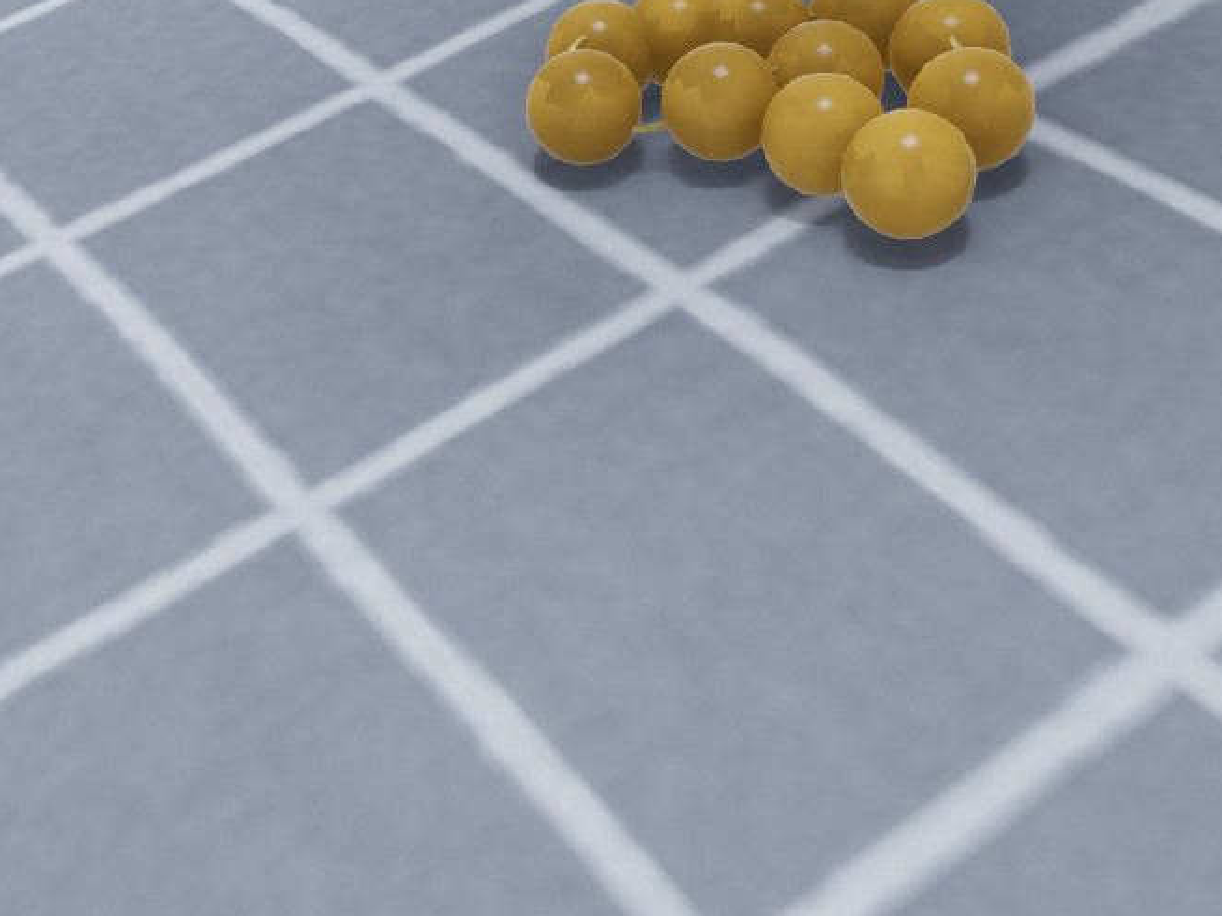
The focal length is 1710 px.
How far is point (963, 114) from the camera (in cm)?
14.9
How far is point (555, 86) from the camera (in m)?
0.161
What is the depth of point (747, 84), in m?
0.156
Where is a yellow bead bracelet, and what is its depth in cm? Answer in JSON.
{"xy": [778, 88], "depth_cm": 15.9}
